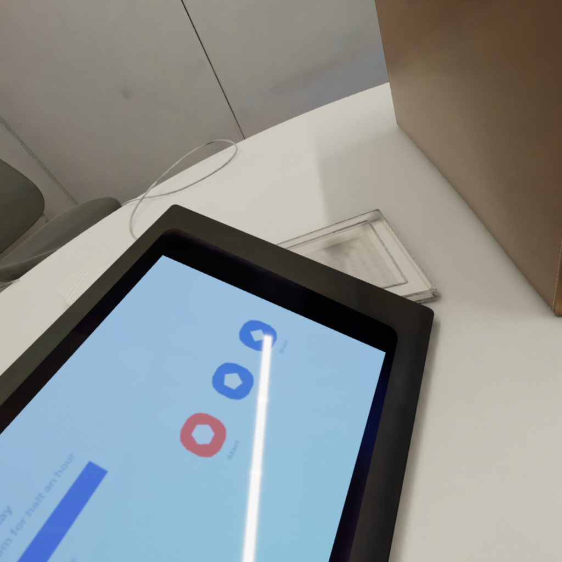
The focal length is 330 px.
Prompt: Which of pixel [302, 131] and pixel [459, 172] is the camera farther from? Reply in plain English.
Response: Pixel [302, 131] is further away.

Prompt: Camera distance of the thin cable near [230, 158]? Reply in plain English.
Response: Around 62.2 cm.

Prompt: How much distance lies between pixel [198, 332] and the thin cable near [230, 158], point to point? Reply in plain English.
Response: About 50.6 cm.

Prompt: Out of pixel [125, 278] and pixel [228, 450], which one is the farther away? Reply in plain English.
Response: Looks like pixel [125, 278].

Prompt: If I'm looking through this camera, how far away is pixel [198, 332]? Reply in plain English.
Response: It's 18.9 cm away.

